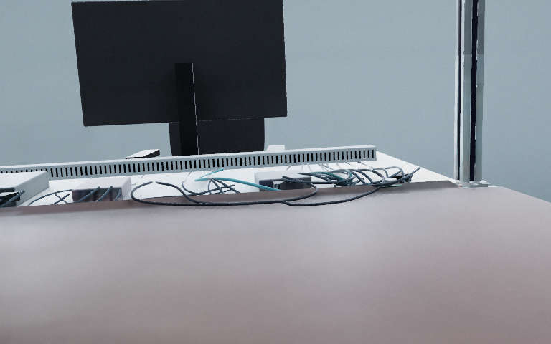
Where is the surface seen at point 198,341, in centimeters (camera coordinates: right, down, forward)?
(-6.3, 13.9, 42.0)

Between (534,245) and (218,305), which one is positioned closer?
(218,305)

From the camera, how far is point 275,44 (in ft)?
4.967

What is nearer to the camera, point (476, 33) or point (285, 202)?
point (285, 202)

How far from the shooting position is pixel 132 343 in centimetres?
42.1

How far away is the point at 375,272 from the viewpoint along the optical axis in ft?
1.828

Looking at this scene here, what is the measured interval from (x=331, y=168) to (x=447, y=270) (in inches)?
31.76

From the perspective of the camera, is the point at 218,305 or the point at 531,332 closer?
the point at 531,332

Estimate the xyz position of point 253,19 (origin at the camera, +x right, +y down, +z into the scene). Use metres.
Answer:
(-0.064, -0.445, 1.495)

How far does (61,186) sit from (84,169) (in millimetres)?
116

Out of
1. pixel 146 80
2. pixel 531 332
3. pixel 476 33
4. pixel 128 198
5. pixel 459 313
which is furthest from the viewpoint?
pixel 146 80

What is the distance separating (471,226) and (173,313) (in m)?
0.447

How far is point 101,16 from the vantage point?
1442 mm

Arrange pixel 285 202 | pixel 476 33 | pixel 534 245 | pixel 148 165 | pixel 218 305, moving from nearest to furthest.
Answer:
pixel 218 305 < pixel 534 245 < pixel 285 202 < pixel 476 33 < pixel 148 165

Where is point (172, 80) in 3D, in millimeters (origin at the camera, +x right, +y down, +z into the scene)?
(-300, -267, 1493)

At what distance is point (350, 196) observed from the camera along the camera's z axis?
3.102 ft

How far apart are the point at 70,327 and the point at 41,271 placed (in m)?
0.180

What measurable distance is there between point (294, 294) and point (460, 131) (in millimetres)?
617

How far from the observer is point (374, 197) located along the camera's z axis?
931 mm

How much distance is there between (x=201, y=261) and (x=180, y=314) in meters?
0.147

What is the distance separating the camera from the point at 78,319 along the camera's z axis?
472mm

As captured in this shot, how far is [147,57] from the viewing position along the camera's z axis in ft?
4.837

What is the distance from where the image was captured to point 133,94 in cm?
148.5
